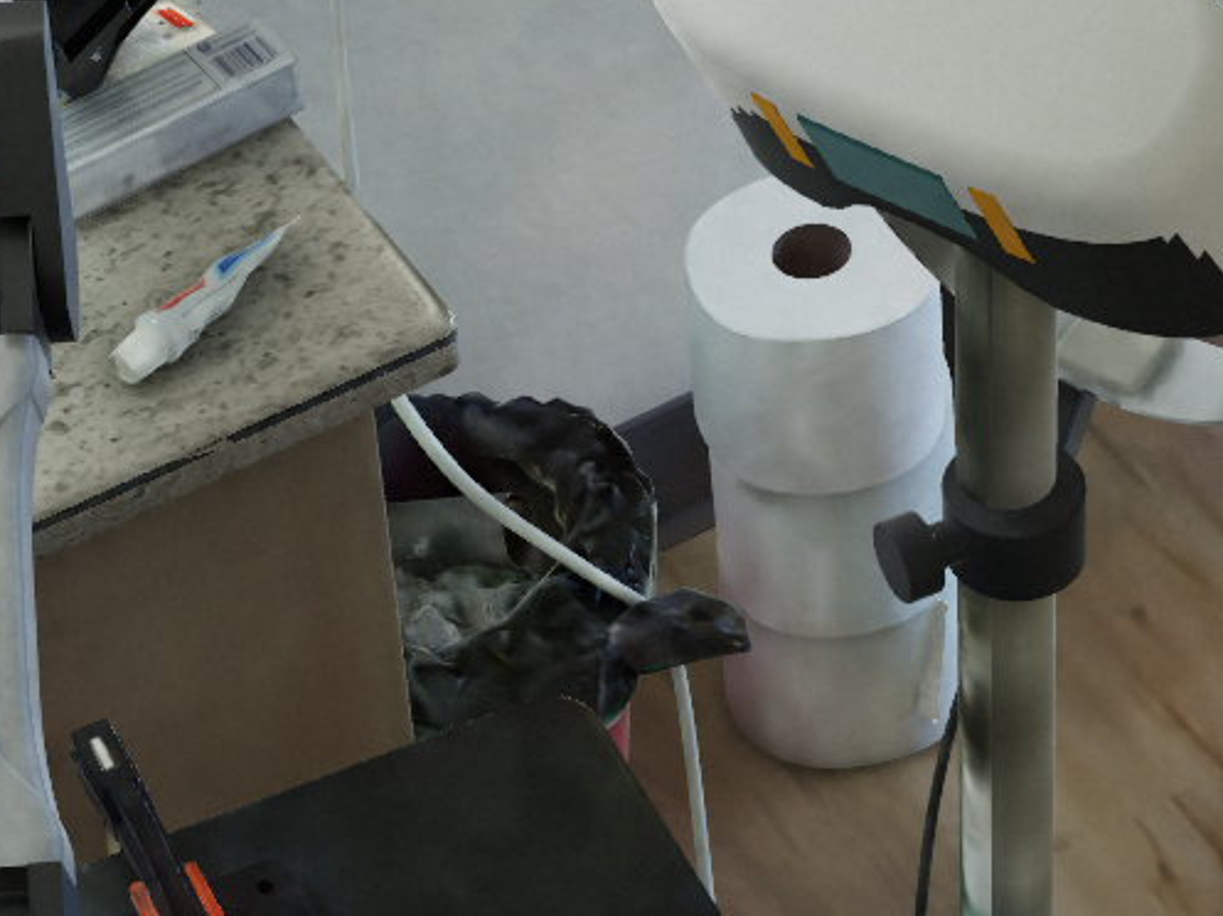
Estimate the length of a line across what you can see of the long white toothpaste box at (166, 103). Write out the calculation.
Actual size ≈ 4.6 cm
Edge pixels: (147, 64), (196, 161)
Size in pixels = √((196 − 147)² + (161 − 64)²) = 109 px
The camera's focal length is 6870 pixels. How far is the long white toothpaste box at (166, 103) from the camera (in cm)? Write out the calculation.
Depth = focal length × actual size ÷ size in pixels = 6870 × 4.6 ÷ 109 = 289.9 cm
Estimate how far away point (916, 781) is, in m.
3.743
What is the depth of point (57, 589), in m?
2.817
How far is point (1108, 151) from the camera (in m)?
1.861
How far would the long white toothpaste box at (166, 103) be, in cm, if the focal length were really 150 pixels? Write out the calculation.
Depth = focal length × actual size ÷ size in pixels = 150 × 4.6 ÷ 109 = 6.3 cm
